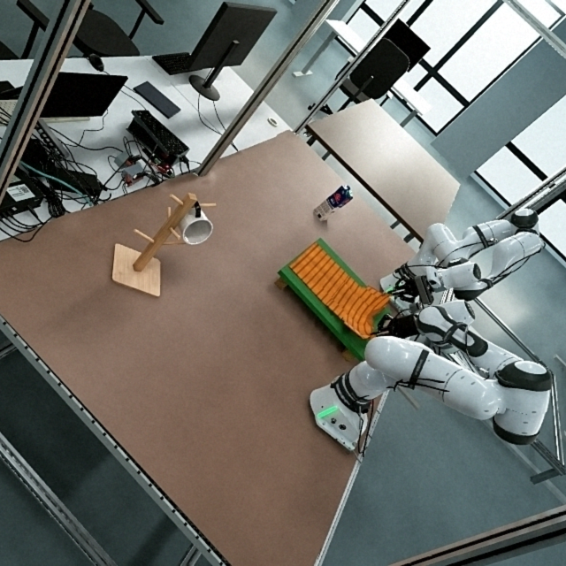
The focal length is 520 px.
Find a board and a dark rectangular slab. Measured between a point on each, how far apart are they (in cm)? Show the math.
Board: at (346, 333), depth ≈ 198.5 cm
Dark rectangular slab: at (171, 110), depth ≈ 244.0 cm
Offset across the image ≈ 122.8 cm
Depth offset = 244.0 − 198.5 = 45.5 cm
Distance = √(offset across the image² + depth offset²) = √(122.8² + 45.5²) = 131.0 cm
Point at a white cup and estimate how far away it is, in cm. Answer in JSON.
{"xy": [194, 225], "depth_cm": 158.1}
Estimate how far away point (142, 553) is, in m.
1.887
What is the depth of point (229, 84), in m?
3.098
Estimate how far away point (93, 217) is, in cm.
168.9
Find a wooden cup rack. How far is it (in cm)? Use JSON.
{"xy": [142, 270], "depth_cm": 165.7}
